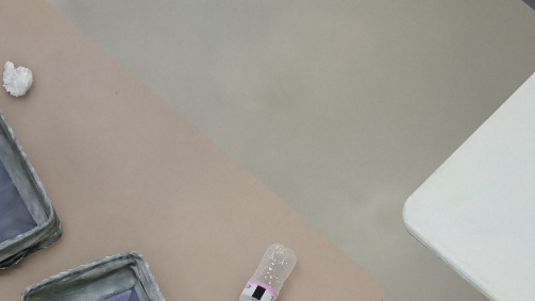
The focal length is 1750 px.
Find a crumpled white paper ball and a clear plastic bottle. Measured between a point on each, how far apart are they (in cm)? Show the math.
Crumpled white paper ball: pixel (16, 87), depth ≈ 309.0 cm
Clear plastic bottle: pixel (283, 260), depth ≈ 291.8 cm
Offset in the image plane ≈ 55.2 cm
Depth offset = 309.0 − 291.8 = 17.2 cm
Distance = √(offset in the image plane² + depth offset²) = √(55.2² + 17.2²) = 57.8 cm
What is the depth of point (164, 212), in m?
3.02
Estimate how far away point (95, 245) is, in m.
3.00
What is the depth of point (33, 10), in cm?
318.2
